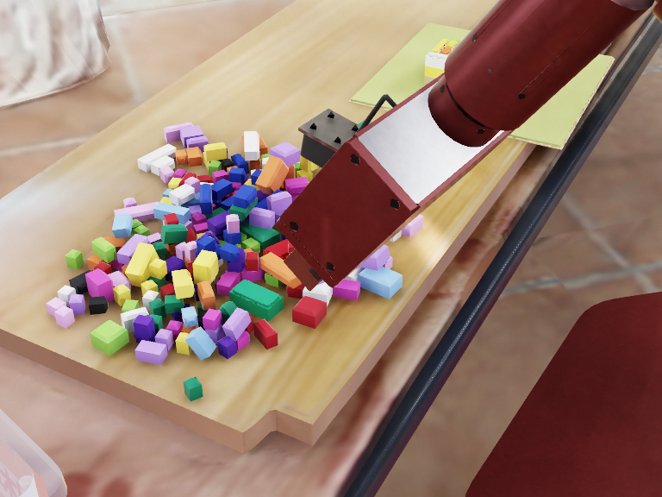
Depth to the light blue brick at (x=384, y=286), please. 62.8 cm
What's the camera's distance to the green brick at (x=248, y=290)? 62.0 cm
Which is at less depth: pixel (x=559, y=148) or the magenta brick at (x=96, y=278)? The magenta brick at (x=96, y=278)
